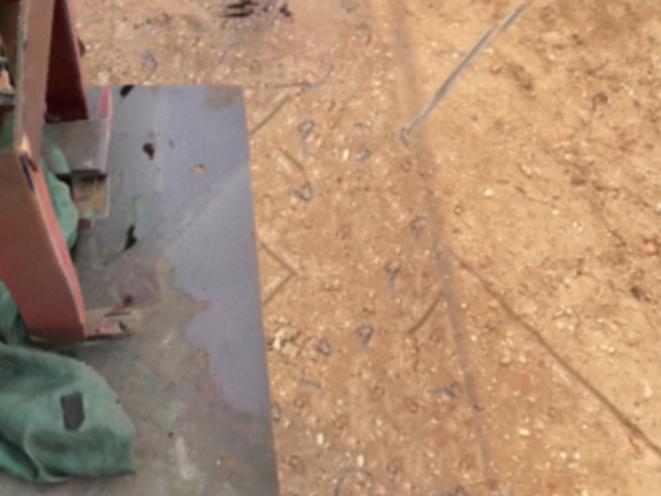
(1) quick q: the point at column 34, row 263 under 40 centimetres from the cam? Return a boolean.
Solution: false
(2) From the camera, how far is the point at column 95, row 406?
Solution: 93.8 centimetres
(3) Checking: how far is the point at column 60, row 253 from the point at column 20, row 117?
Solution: 27.5 centimetres
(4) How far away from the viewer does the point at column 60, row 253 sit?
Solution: 75.2 centimetres
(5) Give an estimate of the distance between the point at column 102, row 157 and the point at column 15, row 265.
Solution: 37.6 centimetres
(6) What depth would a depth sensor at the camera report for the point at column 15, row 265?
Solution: 73.2 centimetres
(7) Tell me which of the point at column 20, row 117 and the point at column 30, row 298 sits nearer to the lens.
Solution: the point at column 20, row 117
